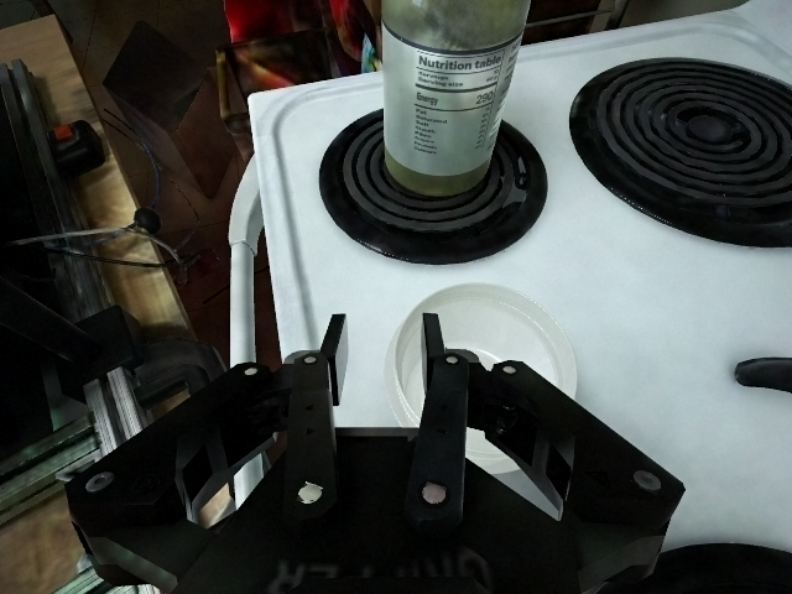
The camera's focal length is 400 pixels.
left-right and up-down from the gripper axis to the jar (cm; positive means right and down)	(+3, -9)
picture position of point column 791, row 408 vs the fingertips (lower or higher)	lower
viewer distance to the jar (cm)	25
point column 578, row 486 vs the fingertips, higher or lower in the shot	lower
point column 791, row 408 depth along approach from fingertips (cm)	4
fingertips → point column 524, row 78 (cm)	36
